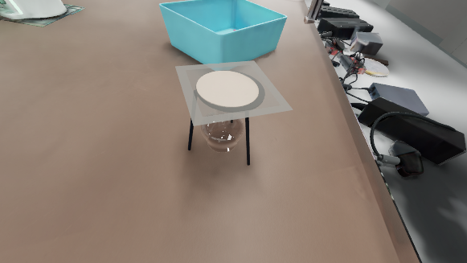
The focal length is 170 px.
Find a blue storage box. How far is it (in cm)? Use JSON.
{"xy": [217, 23], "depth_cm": 62.3}
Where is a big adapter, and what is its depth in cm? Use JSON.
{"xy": [411, 132], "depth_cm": 39.6}
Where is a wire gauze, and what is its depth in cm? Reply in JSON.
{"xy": [232, 95], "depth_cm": 21.5}
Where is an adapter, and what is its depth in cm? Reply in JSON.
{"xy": [408, 157], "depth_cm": 38.4}
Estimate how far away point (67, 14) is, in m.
0.562
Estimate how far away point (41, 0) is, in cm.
50.3
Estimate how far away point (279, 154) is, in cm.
32.9
